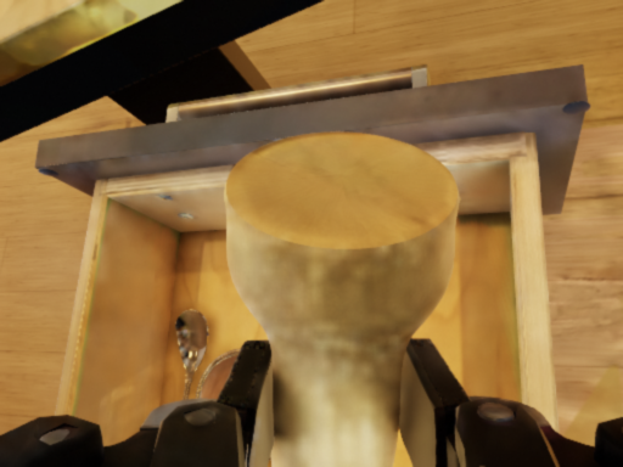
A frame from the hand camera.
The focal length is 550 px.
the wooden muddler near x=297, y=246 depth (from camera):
3.0 inches
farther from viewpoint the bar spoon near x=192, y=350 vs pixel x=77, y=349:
the bar spoon near x=192, y=350
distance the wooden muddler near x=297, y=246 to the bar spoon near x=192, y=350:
13.2 inches
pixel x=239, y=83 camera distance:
18.1 inches
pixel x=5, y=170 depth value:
55.6 inches
